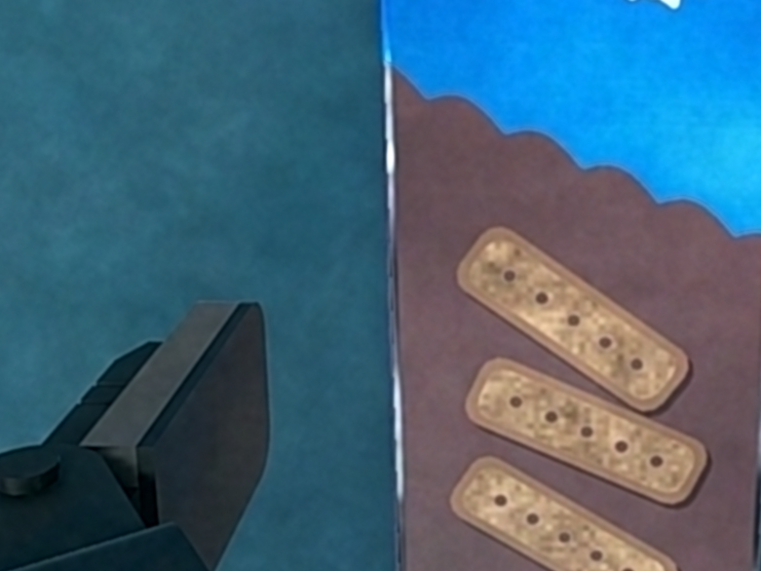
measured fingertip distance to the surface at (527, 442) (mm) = 32
